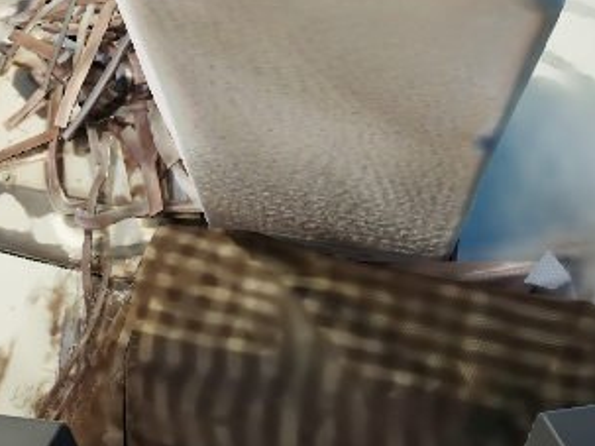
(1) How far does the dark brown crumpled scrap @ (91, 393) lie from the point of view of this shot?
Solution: Close to 242 millimeters.
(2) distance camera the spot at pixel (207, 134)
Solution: Close to 199 millimeters.
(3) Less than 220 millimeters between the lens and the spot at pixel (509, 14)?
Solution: Yep.
